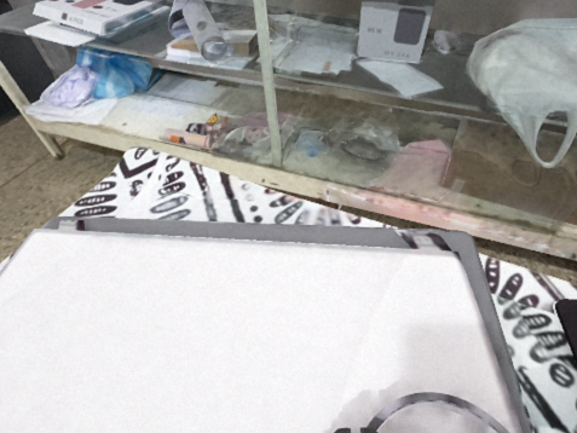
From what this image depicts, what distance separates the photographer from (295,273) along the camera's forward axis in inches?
8.78

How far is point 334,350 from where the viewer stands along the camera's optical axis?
0.187 metres

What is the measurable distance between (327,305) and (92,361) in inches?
5.28

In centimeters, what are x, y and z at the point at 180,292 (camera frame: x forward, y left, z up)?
(22.2, 6.7, -4.9)

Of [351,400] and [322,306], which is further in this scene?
[322,306]

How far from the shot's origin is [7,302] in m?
0.229

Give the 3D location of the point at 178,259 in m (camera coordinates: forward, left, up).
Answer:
(0.240, 0.074, -0.030)

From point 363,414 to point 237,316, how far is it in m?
0.089

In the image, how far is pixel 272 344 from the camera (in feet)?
0.634

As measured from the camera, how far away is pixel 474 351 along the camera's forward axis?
0.178 meters

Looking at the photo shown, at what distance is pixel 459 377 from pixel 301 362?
0.085 m

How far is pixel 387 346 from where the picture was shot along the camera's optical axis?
0.185m

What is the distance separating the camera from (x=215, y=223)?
26.4 cm

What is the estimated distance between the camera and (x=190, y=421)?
17.2cm

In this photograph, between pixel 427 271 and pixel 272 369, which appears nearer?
pixel 272 369

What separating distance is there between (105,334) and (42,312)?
0.046 meters
